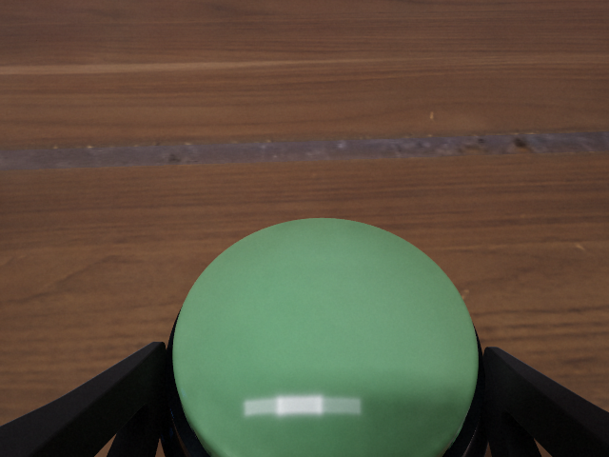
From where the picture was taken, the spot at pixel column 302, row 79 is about 32.6 centimeters away.
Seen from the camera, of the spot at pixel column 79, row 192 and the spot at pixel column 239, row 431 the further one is the spot at pixel column 79, row 192.
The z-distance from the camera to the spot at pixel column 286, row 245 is 12.0 centimeters.
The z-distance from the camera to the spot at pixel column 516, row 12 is 38.9 centimeters.
